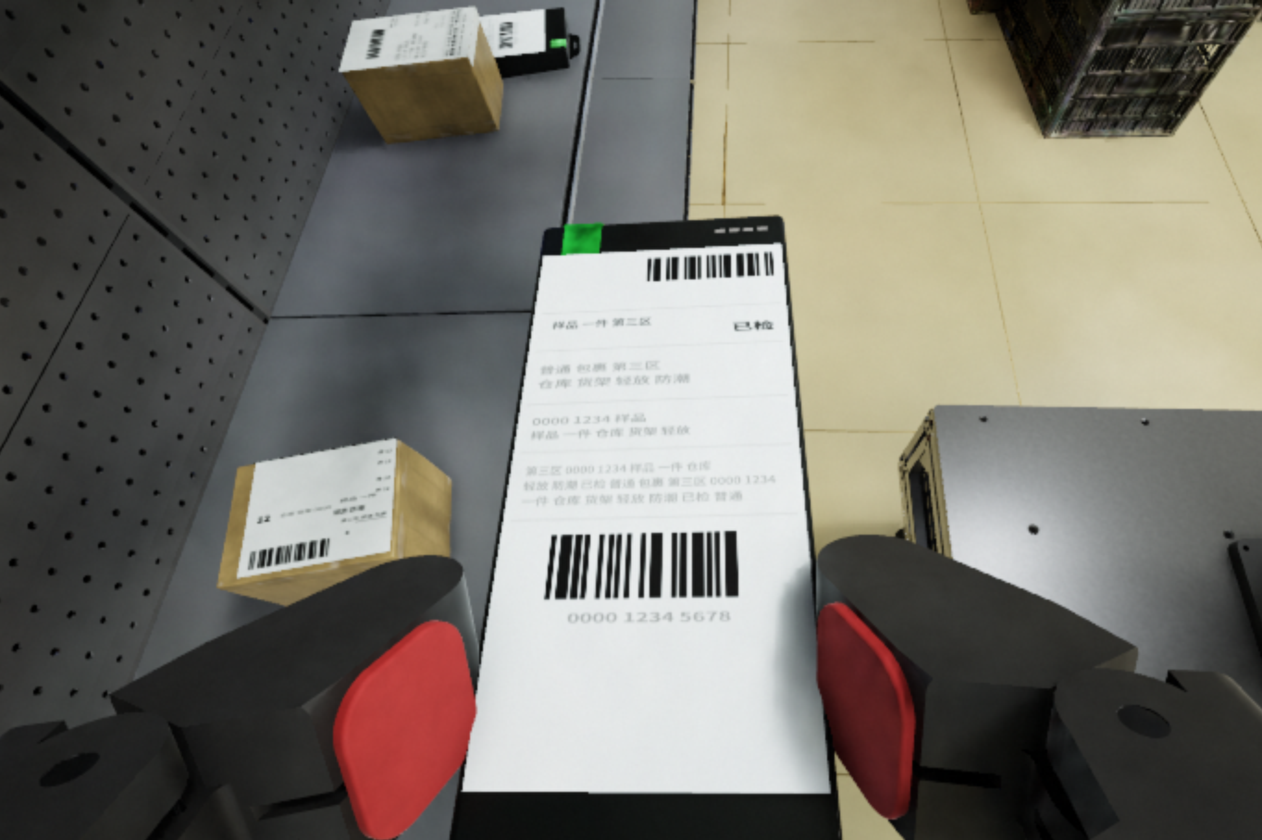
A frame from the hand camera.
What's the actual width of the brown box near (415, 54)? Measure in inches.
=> Approx. 6.1 inches
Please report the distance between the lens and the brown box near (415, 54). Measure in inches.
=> Approx. 24.7 inches
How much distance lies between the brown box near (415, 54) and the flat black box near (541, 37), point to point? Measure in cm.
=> Approx. 16.3 centimetres
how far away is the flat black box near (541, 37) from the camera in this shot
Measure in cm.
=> Approx. 72.5 centimetres
